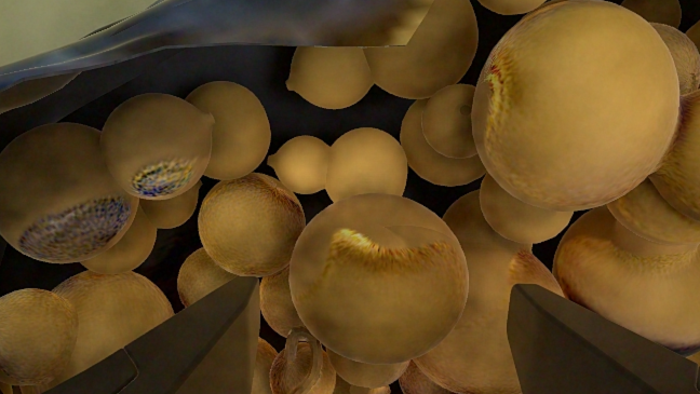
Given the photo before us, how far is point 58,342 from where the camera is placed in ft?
0.395

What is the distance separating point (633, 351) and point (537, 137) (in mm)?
33

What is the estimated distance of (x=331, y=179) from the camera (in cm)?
13.7

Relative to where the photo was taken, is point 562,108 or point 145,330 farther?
point 145,330

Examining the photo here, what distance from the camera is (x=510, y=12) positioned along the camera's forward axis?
0.125 metres

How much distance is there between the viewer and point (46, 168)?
4.11 inches

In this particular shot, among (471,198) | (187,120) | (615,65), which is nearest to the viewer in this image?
(615,65)

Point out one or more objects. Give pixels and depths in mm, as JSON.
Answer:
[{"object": "gourd", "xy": [345, 289], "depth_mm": 110}]

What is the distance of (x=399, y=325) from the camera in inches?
4.31

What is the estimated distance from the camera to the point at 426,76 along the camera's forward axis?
124 mm

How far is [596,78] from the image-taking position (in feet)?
0.295

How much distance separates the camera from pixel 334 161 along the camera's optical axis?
136 millimetres

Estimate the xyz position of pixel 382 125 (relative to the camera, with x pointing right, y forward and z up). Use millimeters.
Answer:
(8, 156, 19)

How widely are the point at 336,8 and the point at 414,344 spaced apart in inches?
2.62

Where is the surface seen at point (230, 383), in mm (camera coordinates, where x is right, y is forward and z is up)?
(-17, 86, -27)

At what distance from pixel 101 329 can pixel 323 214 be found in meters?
0.054

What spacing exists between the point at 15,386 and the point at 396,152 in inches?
4.30

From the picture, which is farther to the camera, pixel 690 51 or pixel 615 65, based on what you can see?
pixel 690 51
